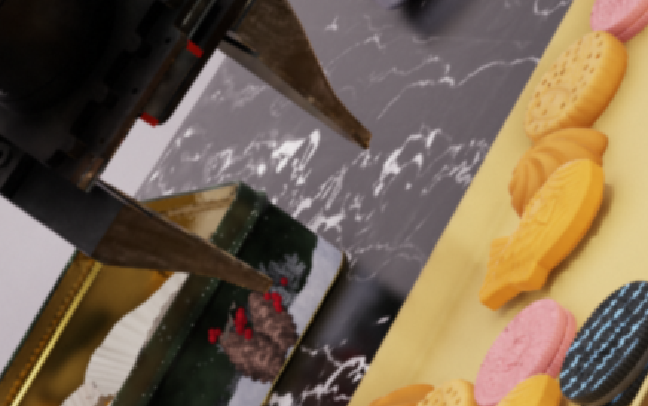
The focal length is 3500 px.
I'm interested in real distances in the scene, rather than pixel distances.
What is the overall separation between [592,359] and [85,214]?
0.18m

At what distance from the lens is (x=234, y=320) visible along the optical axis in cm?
141.1

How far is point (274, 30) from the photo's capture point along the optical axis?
118.3cm

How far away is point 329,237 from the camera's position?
147.6 centimetres

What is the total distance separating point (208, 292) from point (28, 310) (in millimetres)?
406

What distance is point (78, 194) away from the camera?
1191 mm

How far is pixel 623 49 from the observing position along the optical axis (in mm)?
1303

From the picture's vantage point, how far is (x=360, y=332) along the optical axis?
1.38 meters

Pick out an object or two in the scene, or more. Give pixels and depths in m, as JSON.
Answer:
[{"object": "orange round cookie", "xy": [558, 104], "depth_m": 1.302}, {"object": "orange fish-shaped cookie", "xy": [572, 197], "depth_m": 1.229}]

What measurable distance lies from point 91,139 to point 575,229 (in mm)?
179

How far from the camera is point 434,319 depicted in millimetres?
1302

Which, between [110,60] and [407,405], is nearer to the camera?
[110,60]

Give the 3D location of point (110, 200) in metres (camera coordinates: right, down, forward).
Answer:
(-0.072, -0.001, 1.179)

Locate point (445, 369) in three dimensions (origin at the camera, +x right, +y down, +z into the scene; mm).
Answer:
(44, 60, 1273)

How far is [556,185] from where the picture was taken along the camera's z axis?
4.068 feet

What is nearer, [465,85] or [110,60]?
[110,60]

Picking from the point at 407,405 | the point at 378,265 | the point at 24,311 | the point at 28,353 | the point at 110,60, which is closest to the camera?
the point at 110,60

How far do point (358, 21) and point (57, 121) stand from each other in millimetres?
461
